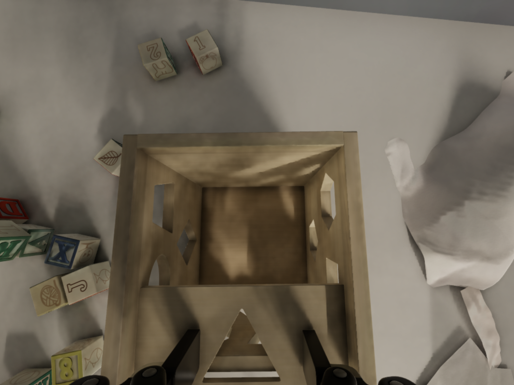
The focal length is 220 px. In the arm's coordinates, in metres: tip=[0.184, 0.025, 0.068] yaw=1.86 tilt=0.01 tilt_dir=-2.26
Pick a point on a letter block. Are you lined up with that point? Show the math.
Letter block: at (60, 252)
Where the gripper would land: (258, 288)
Offset right in the picture ≈ -0.207 m
Offset up in the picture ≈ 0.041 m
Picture right, in the arm's axes = (cos(yaw), sin(yaw)) = (cos(1.86), sin(1.86)) = (-0.285, 0.958)
Picture up, in the arm's axes = (-sin(yaw), cos(yaw)) = (-0.958, -0.285)
Move = offset right × picture right + offset up × picture up = -0.207 × (-0.285, 0.958) + 0.041 × (-0.958, -0.285) = (0.020, -0.210) m
New position = tip + move = (0.184, 0.025) + (0.020, -0.210) = (0.204, -0.185) m
Length of the move = √(0.020² + (-0.210)²) = 0.211 m
Lined up (within 0.02 m)? 0.211 ≥ 0.02, so no
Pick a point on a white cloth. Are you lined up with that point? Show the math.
White cloth: at (471, 231)
Where the gripper would land: (258, 288)
Offset right in the picture ≈ 0.219 m
Offset up in the picture ≈ 0.063 m
Picture right, in the arm's axes = (cos(yaw), sin(yaw)) = (cos(1.86), sin(1.86)) = (-0.285, 0.958)
Picture up, in the arm's axes = (-sin(yaw), cos(yaw)) = (-0.958, -0.285)
Move = offset right × picture right + offset up × picture up = 0.219 × (-0.285, 0.958) + 0.063 × (-0.958, -0.285) = (-0.123, 0.192) m
New position = tip + move = (0.184, 0.025) + (-0.123, 0.192) = (0.061, 0.217) m
Length of the move = √((-0.123)² + 0.192²) = 0.228 m
Lined up (within 0.02 m)? 0.228 ≥ 0.02, so no
